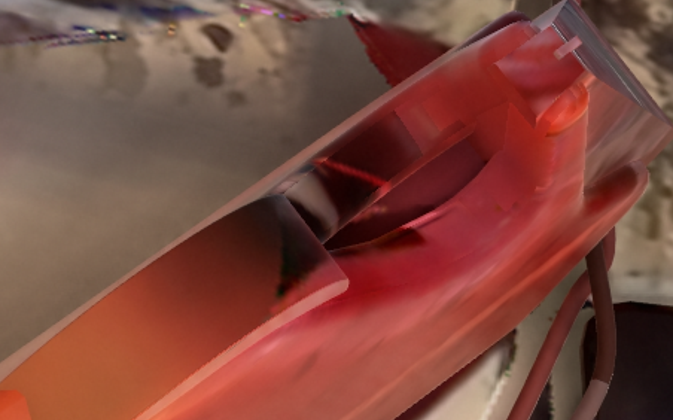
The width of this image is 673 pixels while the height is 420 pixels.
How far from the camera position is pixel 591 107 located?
1.983 ft

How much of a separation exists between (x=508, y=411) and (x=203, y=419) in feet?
0.365

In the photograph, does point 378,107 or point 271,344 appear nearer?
point 271,344

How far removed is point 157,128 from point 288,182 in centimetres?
8.3

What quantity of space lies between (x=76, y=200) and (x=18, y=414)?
12.6 centimetres

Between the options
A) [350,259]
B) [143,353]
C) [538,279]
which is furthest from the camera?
[538,279]

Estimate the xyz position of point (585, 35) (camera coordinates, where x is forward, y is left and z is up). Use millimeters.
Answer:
(631, -45, 32)

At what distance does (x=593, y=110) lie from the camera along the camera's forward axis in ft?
1.990

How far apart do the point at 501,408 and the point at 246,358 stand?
117 mm

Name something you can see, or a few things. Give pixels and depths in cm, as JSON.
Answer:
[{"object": "red tape dispenser", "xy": [521, 107], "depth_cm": 58.9}]

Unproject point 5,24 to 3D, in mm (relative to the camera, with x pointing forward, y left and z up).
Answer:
(673, 64, 36)

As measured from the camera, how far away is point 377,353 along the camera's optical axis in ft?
2.019

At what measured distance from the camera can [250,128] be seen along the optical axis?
0.677 m

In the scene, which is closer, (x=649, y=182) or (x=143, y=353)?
(x=143, y=353)

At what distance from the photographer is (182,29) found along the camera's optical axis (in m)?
0.680

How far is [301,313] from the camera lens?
0.568 m

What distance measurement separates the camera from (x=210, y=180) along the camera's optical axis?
0.672 meters

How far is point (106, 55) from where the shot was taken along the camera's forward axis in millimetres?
675
